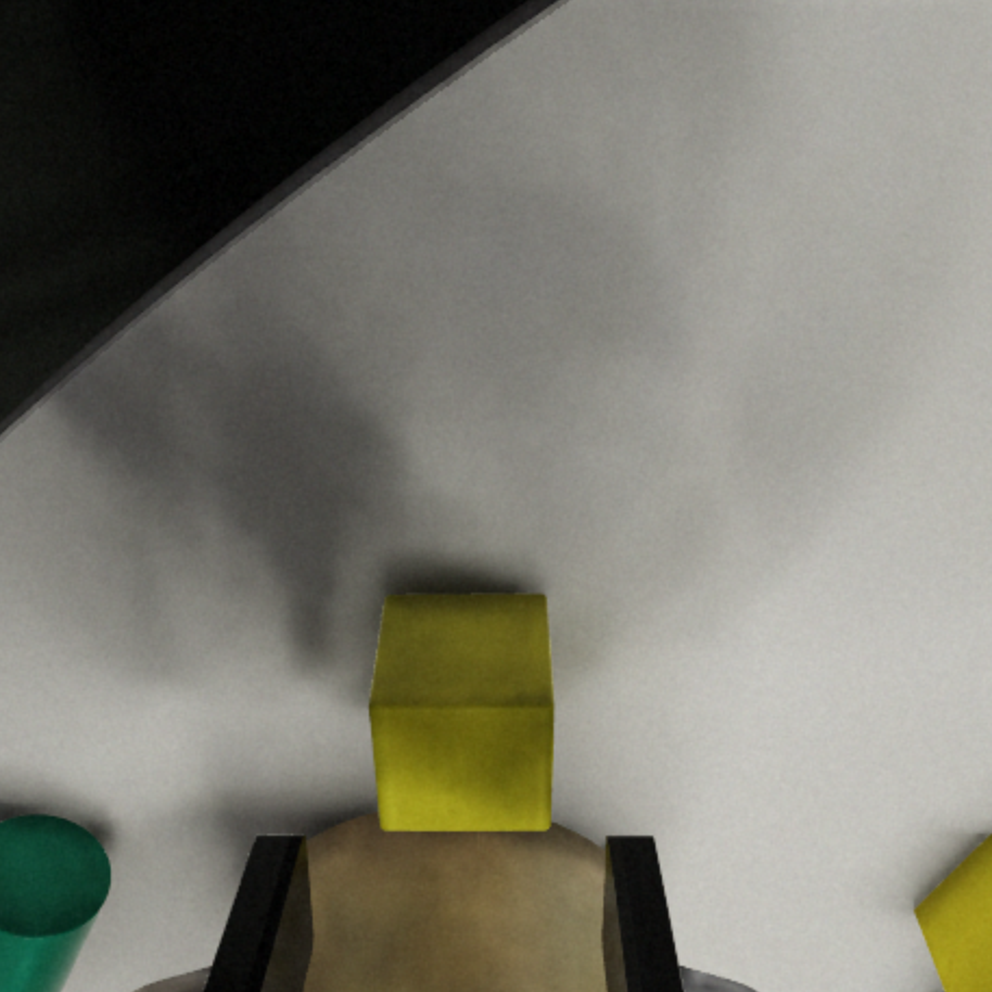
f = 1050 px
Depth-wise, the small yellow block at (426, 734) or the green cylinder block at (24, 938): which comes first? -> the small yellow block
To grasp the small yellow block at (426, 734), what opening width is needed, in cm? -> 3 centimetres
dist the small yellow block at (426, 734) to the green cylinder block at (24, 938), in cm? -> 10 centimetres
